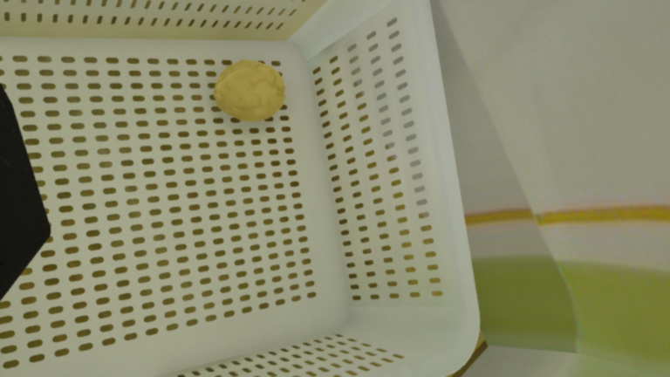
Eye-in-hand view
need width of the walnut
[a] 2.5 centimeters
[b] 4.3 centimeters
[b]
